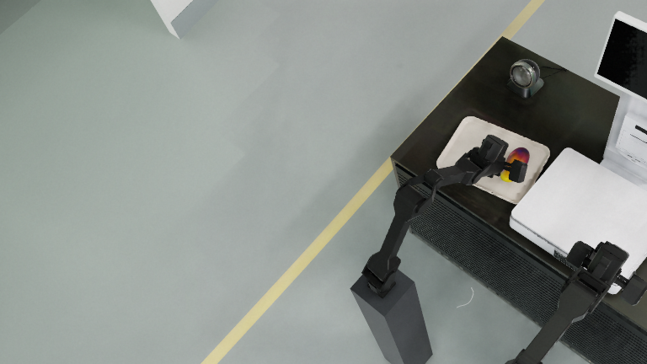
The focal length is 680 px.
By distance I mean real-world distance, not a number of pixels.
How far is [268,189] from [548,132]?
148.8cm

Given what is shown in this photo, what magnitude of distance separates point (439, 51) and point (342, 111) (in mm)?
594

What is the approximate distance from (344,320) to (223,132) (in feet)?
4.00

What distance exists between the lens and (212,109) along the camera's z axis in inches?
142.66

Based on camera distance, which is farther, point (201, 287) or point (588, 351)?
point (201, 287)

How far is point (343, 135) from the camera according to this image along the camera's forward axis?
337.6 cm

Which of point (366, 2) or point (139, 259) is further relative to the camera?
point (366, 2)

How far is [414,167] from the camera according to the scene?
2.28 metres

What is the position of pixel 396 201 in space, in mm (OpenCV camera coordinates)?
(196, 53, 1821)

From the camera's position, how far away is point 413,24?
3624mm

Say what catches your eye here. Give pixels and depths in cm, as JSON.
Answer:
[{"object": "black barcode scanner", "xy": [521, 80], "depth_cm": 225.8}]

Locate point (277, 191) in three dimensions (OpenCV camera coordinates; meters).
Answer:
(-0.223, 0.047, 3.297)

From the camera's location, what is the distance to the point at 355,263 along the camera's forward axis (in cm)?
303.5

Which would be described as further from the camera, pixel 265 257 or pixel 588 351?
pixel 265 257

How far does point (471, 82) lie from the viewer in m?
2.40

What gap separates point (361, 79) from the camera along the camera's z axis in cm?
351.7

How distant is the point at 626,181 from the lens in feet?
6.58

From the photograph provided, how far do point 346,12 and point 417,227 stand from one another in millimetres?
1543
